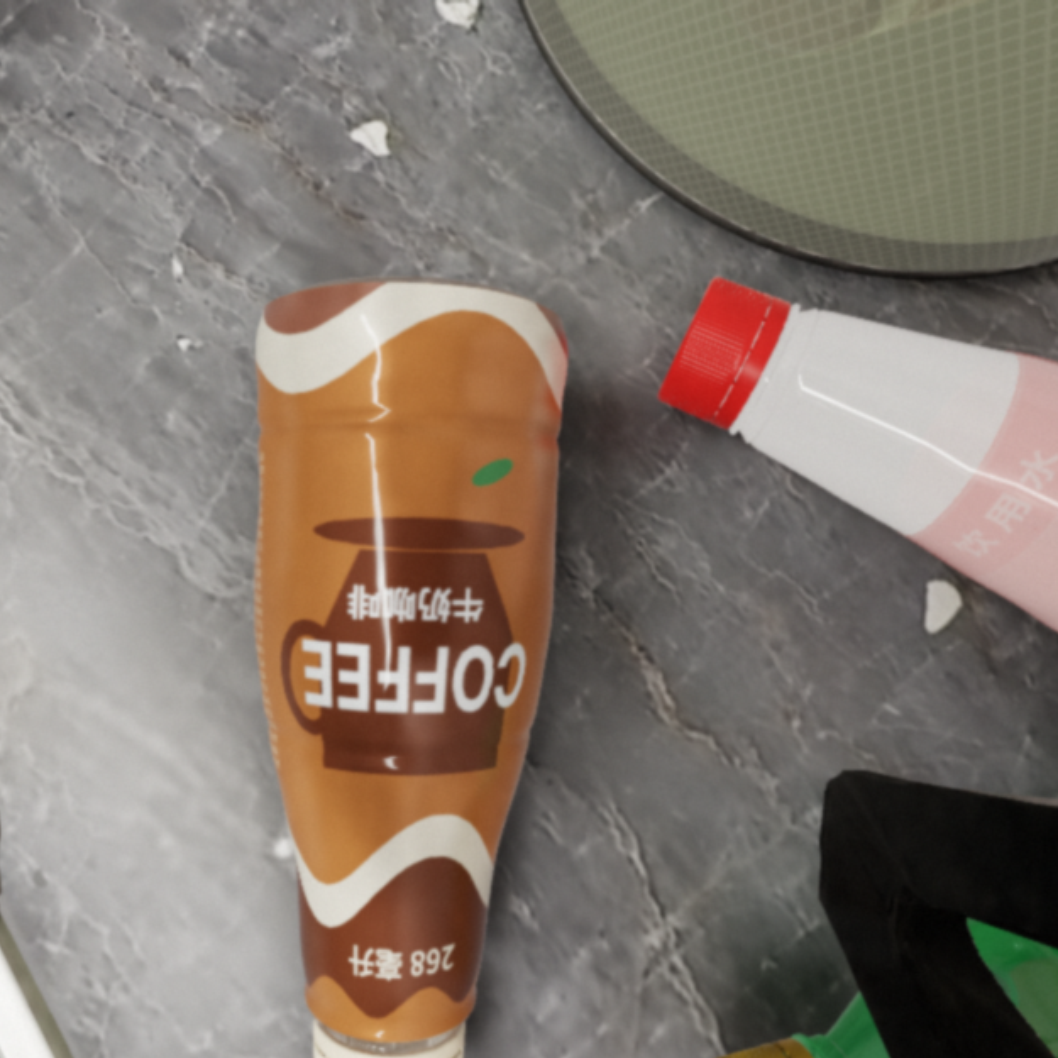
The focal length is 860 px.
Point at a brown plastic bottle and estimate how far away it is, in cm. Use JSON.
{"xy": [383, 637], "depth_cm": 14.5}
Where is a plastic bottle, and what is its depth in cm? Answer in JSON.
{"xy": [1052, 493], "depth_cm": 16.2}
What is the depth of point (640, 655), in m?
0.203
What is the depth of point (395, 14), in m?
0.223
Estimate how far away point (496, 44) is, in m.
0.222
